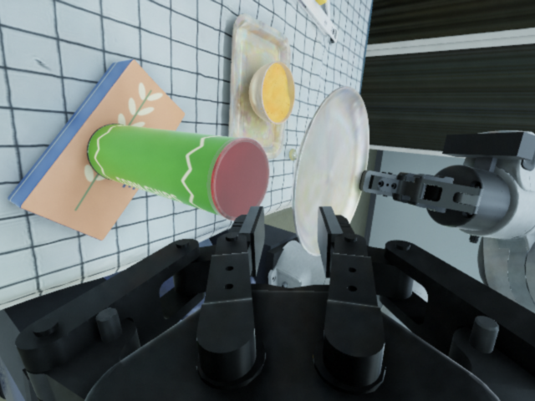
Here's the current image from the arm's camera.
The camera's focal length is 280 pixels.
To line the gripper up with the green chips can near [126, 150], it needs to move 0.156 m left.
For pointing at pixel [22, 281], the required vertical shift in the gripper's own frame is down.
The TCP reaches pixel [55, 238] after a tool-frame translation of 0.284 m left, 0.092 m down and 0.153 m forward.
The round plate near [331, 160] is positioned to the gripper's right.
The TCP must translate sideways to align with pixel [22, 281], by 0.305 m left.
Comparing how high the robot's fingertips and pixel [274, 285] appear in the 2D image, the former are higher.
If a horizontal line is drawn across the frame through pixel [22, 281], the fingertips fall above it.
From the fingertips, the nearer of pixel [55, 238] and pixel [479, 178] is pixel [479, 178].
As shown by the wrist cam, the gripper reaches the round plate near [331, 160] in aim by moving up.
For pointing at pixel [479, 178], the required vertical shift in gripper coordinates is down.
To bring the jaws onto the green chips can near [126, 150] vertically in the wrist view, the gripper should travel 0.021 m up.
